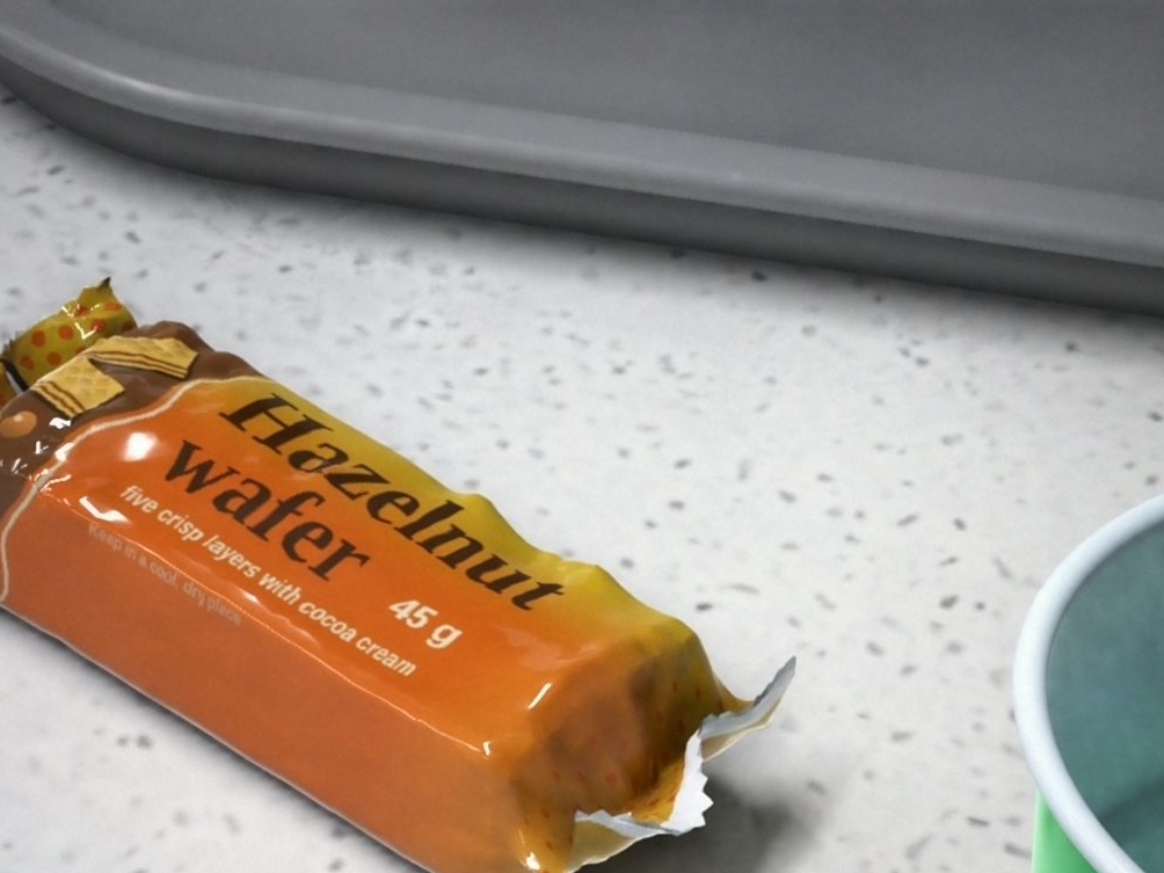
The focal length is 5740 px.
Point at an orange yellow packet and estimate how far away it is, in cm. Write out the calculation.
Location: (199, 488)
Edge pixels: (214, 738), (378, 441)
Size in the image = sqrt((378 - 214)^2 + (738 - 441)^2) = 339 px
True size: about 4.3 cm
Distance from the camera = focal length * true size / size in the image = 5740 * 4.3 / 339 = 72.8 cm
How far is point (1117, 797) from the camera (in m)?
0.558
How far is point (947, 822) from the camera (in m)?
0.698
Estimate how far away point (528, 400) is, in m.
0.762
